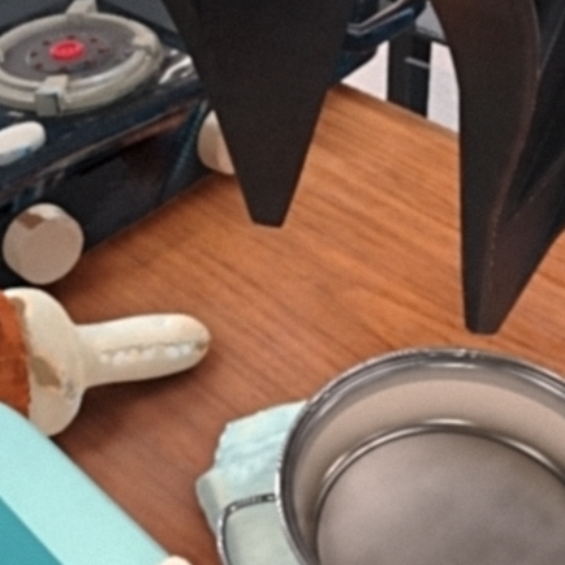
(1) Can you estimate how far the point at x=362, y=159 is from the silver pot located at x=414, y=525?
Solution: about 20.3 cm
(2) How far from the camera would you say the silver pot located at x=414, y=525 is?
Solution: about 28.5 cm
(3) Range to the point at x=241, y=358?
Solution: about 35.1 cm
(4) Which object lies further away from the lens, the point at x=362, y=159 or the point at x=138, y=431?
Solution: the point at x=362, y=159
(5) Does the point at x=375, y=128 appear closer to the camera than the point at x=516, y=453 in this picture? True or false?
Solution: false
